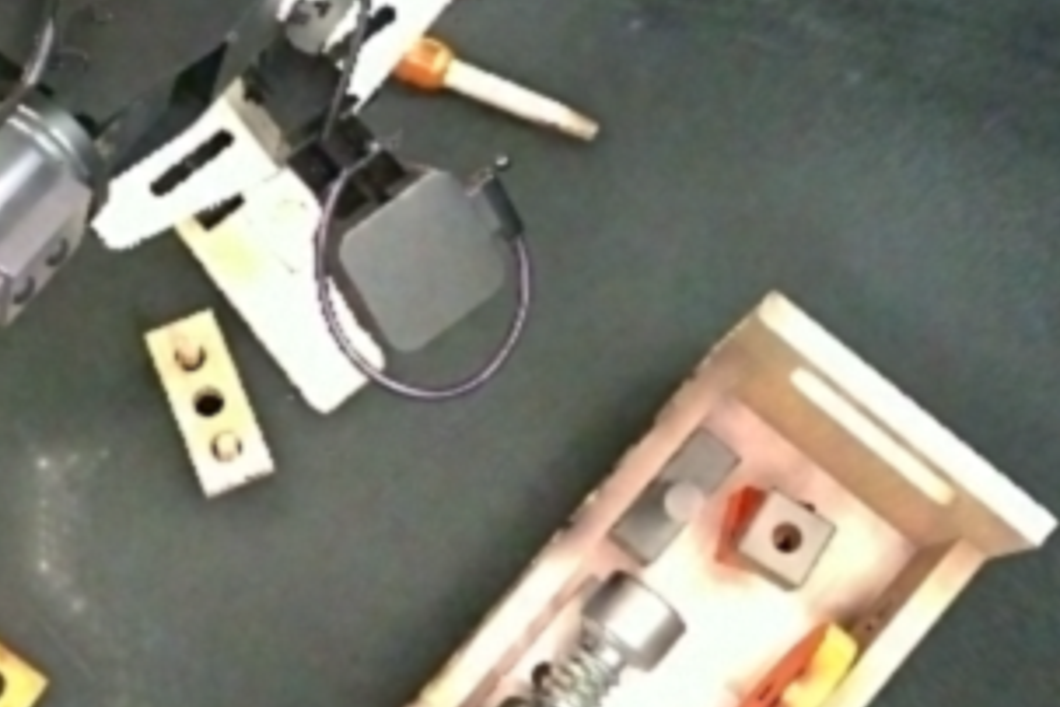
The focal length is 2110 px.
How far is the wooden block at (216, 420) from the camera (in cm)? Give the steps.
Real size ≈ 6.9 cm
Edge pixels: (177, 322), (240, 478)
Size in the image = √((240 − 177)² + (478 − 322)²) = 168 px
Distance from the camera = focal length × real size ÷ size in the image = 2110 × 6.9 ÷ 168 = 86.7 cm
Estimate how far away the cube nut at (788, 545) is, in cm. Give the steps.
Real size ≈ 3.1 cm
Edge pixels: (746, 518), (817, 563)
Size in the image = √((817 − 746)² + (563 − 518)²) = 84 px
Distance from the camera = focal length × real size ÷ size in the image = 2110 × 3.1 ÷ 84 = 77.9 cm
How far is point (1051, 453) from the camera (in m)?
0.859
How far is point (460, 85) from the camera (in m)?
0.881
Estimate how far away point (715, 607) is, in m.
0.839
